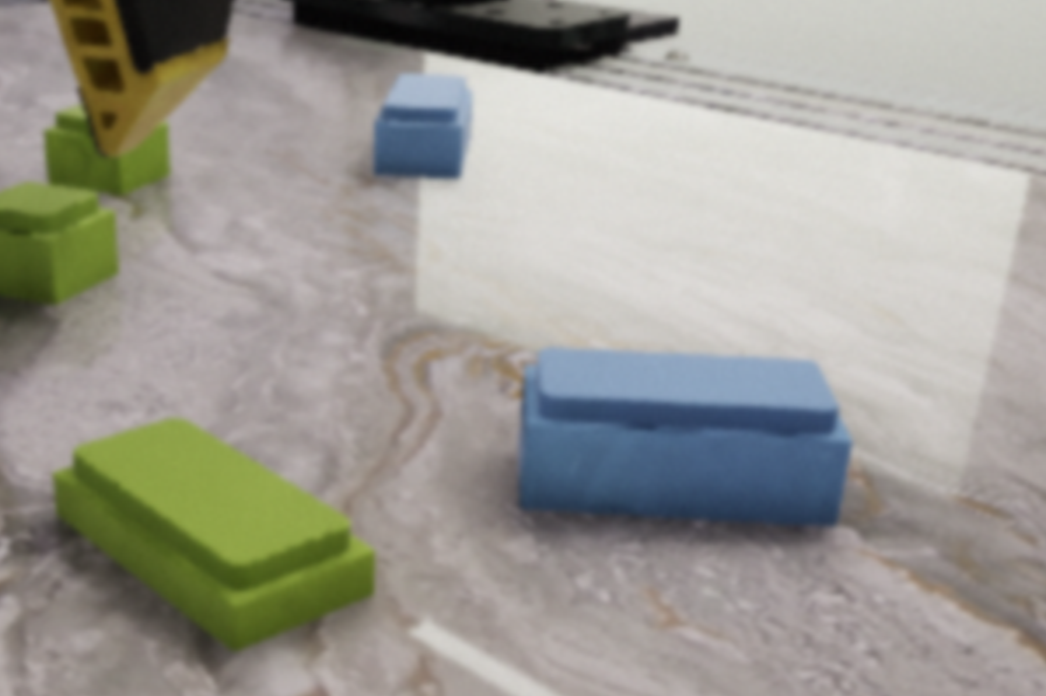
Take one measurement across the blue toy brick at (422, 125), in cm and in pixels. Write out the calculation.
True size ≈ 3.5 cm
Edges: (375, 125), (472, 125)
Size in the image = 472 − 375 = 97 px
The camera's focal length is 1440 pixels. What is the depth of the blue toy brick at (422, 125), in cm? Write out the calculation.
Distance = focal length × true size ÷ size in the image = 1440 × 3.5 ÷ 97 = 52.0 cm
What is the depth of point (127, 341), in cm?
37.7
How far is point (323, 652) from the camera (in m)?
0.249
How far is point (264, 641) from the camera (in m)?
0.252
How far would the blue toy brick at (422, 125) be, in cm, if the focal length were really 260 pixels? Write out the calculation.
Distance = focal length × true size ÷ size in the image = 260 × 3.5 ÷ 97 = 9.4 cm
